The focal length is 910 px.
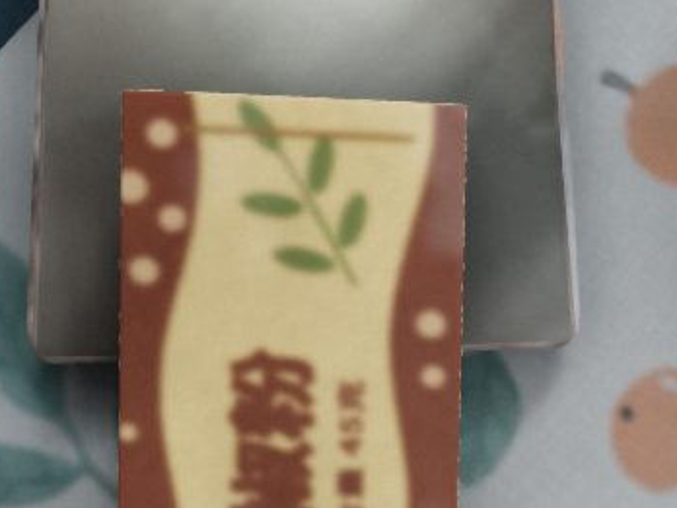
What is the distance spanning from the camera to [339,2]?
0.170m

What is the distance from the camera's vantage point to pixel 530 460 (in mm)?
183

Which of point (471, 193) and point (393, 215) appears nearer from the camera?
point (393, 215)

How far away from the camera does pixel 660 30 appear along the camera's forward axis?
0.628 feet

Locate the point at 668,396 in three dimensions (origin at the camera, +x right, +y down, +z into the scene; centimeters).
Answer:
(6.6, 2.8, 18.5)

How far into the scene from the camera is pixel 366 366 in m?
0.150

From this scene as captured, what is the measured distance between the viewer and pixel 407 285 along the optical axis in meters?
0.147

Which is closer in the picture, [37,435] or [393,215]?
[393,215]

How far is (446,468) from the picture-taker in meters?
0.153

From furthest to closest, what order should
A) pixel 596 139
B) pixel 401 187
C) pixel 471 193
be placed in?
1. pixel 596 139
2. pixel 471 193
3. pixel 401 187

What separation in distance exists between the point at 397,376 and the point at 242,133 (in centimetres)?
4.7

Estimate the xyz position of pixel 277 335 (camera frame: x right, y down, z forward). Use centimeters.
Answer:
(-1.0, 1.3, 14.8)

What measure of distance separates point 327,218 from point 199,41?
0.048 m

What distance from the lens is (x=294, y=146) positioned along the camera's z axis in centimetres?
14.3

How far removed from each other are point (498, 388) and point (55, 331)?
86 millimetres

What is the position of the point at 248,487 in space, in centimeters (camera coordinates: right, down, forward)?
(-1.5, 3.8, 15.3)

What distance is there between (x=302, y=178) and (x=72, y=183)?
49 millimetres

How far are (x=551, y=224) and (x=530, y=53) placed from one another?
33 millimetres

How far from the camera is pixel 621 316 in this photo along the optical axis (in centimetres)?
18.6

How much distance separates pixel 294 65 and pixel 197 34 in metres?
0.019

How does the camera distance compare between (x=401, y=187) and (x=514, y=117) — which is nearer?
(x=401, y=187)

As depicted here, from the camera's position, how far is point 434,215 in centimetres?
14.5

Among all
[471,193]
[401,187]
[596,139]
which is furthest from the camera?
[596,139]
